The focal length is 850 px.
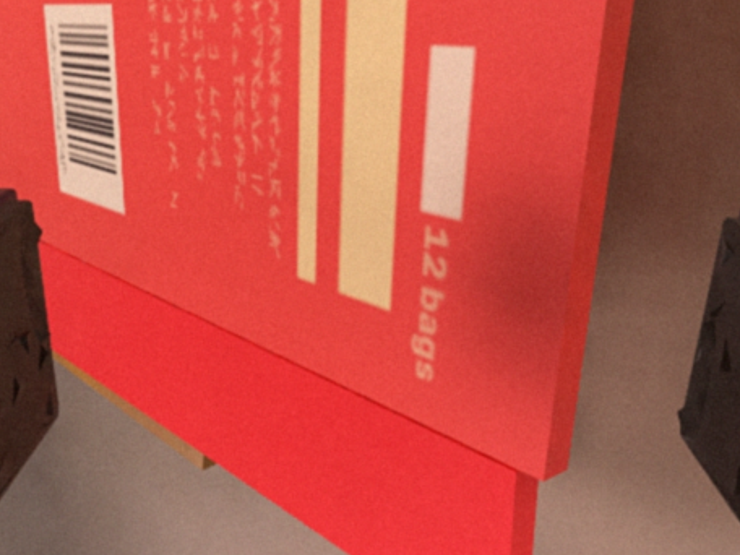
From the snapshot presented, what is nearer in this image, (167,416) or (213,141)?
(213,141)

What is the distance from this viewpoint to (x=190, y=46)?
0.577 ft

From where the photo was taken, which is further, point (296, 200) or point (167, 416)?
point (167, 416)

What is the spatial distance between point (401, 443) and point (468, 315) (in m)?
0.030

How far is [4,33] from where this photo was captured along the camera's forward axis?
24.7cm

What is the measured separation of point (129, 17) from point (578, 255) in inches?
4.90

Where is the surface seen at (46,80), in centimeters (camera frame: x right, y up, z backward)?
(-8.8, 5.3, -23.1)

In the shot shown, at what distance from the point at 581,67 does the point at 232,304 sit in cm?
9.5

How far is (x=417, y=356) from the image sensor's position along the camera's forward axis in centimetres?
14.0

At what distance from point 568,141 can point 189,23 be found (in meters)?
0.094

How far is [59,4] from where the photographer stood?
0.713 ft

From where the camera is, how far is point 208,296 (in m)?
0.187

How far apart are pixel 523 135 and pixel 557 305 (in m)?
0.024

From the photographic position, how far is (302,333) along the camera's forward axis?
0.163 meters

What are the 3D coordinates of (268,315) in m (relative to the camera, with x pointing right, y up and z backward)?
(-0.021, -0.008, -0.171)

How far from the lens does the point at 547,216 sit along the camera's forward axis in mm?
118

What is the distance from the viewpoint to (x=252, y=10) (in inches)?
6.25

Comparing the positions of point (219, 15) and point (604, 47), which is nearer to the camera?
point (604, 47)

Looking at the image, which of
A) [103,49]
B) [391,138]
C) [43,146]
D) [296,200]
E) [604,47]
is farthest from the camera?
[43,146]

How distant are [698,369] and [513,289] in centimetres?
3.6

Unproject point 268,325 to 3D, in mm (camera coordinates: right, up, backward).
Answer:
(-21, -10, -171)

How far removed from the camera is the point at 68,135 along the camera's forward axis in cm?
22.6

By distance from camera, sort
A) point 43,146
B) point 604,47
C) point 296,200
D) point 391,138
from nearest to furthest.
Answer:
1. point 604,47
2. point 391,138
3. point 296,200
4. point 43,146
